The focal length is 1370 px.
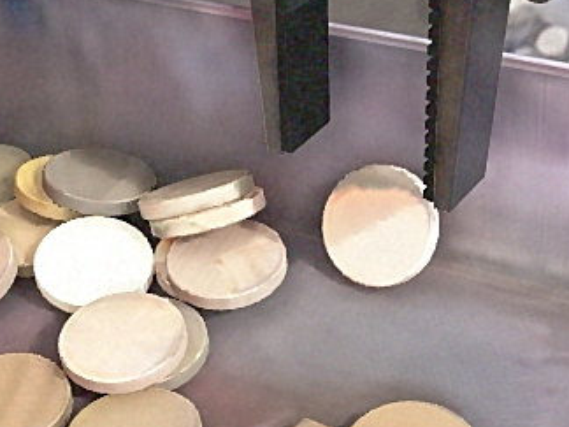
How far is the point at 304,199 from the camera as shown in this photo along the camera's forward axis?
413 mm

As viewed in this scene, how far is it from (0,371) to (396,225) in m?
0.116

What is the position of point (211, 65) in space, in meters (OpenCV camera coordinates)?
(-0.022, -0.044, 0.404)

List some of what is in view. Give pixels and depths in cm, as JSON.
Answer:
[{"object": "wooden disc", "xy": [374, 202], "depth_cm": 38.9}]

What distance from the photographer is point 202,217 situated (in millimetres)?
388

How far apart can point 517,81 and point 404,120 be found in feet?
0.119

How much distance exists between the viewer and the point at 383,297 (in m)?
0.389

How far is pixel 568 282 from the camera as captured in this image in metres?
0.383

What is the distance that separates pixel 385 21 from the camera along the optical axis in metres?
1.970

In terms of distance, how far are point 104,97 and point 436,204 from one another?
0.423ft

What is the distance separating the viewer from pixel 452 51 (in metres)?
0.322

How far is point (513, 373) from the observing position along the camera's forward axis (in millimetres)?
363

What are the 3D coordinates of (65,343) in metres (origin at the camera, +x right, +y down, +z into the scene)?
(-0.059, 0.035, 0.370)

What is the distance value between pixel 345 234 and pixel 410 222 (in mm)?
21

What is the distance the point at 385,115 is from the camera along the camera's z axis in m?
0.386
